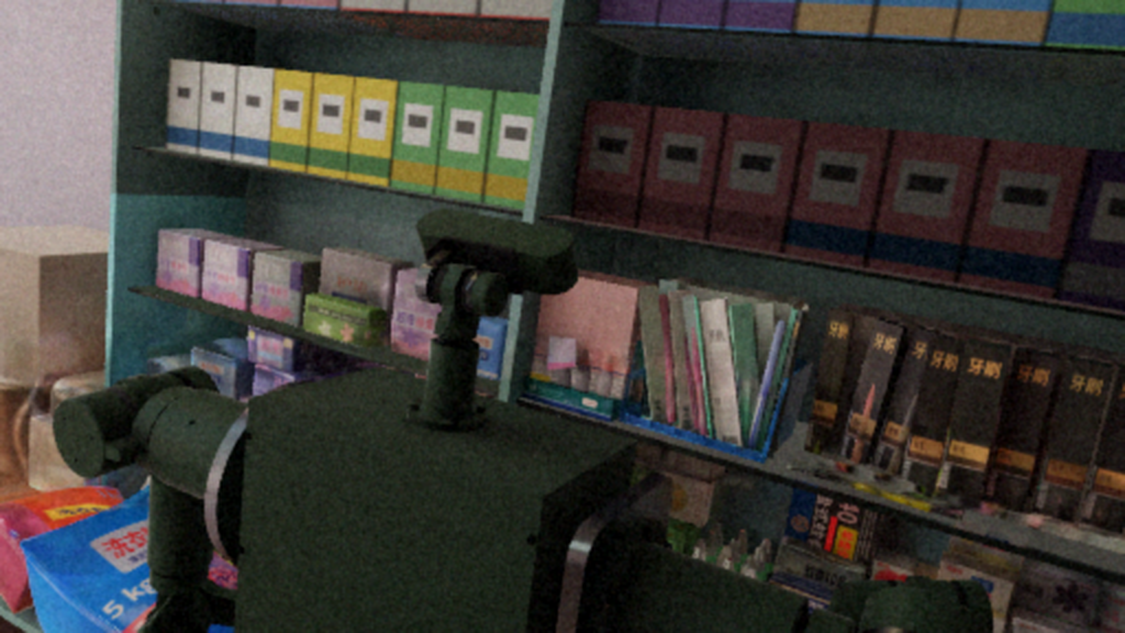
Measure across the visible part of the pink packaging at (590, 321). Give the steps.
Actual span ≈ 19.0 cm
Edges: (573, 388), (603, 272)
Span in the image = √((603 - 573)² + (388 - 272)²) = 120 px
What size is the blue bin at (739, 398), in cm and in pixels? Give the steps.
Actual span ≈ 27.2 cm
Edges: (633, 361), (806, 389)
Span in the image = √((806 - 633)² + (389 - 361)²) = 175 px
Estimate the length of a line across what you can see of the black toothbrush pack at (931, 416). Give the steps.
Actual span ≈ 20.3 cm
Edges: (917, 483), (949, 338)
Span in the image = √((949 - 917)² + (483 - 338)²) = 148 px
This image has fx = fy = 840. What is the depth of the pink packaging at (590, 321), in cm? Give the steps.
Distance from the camera = focal length · actual span / span in the image = 840 · 19.0 / 120 = 133.0 cm
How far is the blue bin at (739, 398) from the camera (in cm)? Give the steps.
Distance from the camera = focal length · actual span / span in the image = 840 · 27.2 / 175 = 130.6 cm
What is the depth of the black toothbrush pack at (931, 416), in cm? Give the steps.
Distance from the camera = focal length · actual span / span in the image = 840 · 20.3 / 148 = 115.2 cm
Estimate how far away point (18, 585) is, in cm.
151.3
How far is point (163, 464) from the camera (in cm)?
85.1
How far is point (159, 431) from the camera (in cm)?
85.4
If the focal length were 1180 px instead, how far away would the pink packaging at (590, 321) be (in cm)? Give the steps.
Distance from the camera = focal length · actual span / span in the image = 1180 · 19.0 / 120 = 186.8 cm
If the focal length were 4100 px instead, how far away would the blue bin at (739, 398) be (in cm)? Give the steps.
Distance from the camera = focal length · actual span / span in the image = 4100 · 27.2 / 175 = 637.3 cm
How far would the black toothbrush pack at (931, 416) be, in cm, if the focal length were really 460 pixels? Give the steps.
Distance from the camera = focal length · actual span / span in the image = 460 · 20.3 / 148 = 63.1 cm
